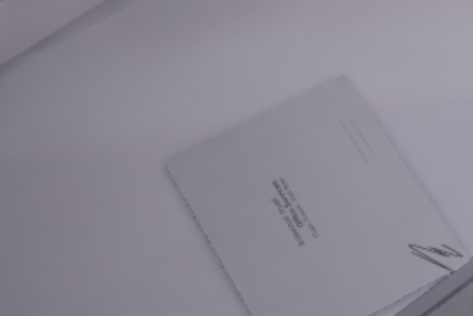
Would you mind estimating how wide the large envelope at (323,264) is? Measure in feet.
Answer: roughly 0.8 feet
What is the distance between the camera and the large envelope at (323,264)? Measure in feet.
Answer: roughly 6.8 feet
